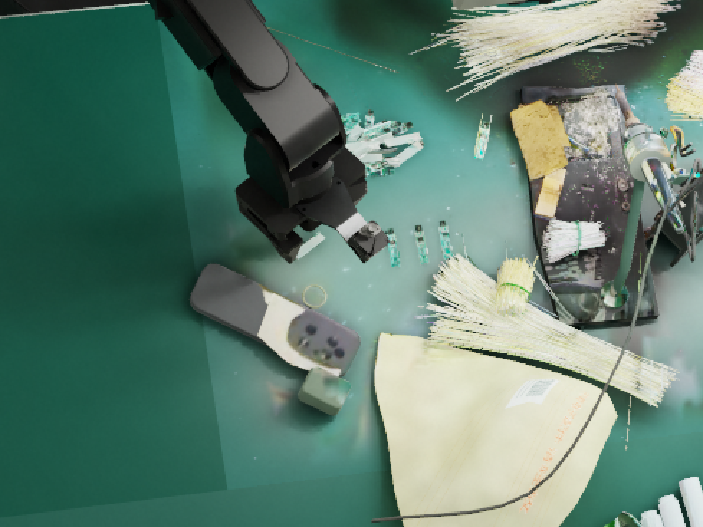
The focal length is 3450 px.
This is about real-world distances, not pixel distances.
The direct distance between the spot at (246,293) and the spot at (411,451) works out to 0.2 m.
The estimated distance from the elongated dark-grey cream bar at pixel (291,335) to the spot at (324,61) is 0.3 m.
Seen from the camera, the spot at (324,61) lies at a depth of 3.2 m.
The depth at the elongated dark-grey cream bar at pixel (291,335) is 3.1 m.
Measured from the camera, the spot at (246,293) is 3.1 m away.
